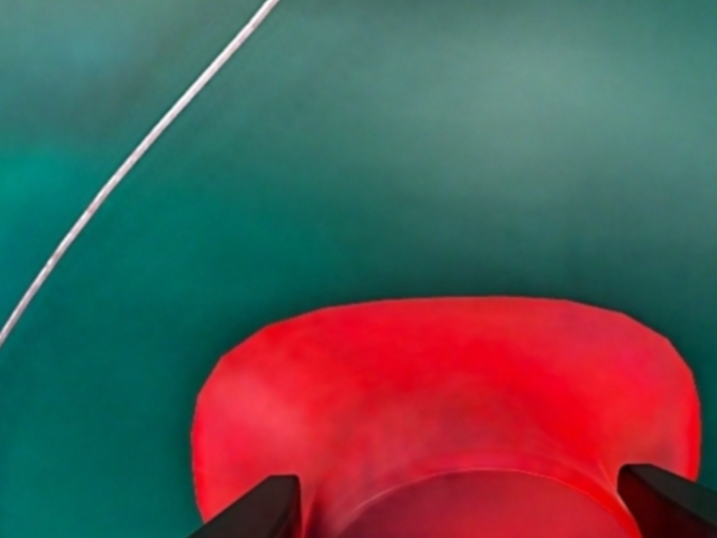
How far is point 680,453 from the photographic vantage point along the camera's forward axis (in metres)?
0.13

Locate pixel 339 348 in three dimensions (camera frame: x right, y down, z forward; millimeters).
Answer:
(-3, 12, 117)

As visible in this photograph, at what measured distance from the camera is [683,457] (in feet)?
0.41

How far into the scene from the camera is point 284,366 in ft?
0.39

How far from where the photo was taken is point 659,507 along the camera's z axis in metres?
0.09

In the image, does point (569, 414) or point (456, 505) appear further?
point (569, 414)

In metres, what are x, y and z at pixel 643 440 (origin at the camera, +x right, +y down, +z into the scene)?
(0.043, 0.026, 0.117)

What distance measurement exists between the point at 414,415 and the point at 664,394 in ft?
0.15

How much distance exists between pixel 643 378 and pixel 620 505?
35mm

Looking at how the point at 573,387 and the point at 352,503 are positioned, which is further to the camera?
the point at 573,387

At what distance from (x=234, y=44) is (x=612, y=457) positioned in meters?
0.08

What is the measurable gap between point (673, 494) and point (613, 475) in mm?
20

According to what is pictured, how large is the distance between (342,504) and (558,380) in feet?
0.13

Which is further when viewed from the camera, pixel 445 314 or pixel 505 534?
pixel 445 314

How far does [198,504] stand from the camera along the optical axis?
0.13 metres

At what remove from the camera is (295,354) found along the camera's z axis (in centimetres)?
12.0

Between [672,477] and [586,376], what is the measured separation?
2.0 centimetres

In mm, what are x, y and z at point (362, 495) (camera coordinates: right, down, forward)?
(0, 25, 88)

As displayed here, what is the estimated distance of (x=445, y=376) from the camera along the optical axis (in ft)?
0.36

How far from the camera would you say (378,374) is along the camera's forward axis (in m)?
0.11

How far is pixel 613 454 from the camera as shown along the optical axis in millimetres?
112
